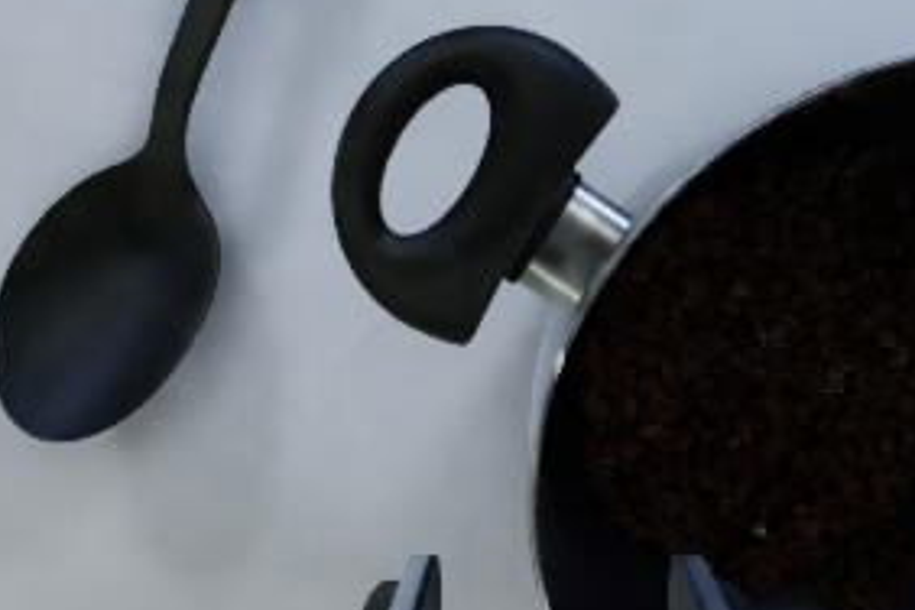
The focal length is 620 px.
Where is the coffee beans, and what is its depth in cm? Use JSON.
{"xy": [718, 540], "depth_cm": 28.1}
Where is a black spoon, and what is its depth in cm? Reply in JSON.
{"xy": [141, 293], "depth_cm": 25.8}
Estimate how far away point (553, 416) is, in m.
0.259
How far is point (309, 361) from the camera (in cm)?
27.1
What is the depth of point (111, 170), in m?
0.236
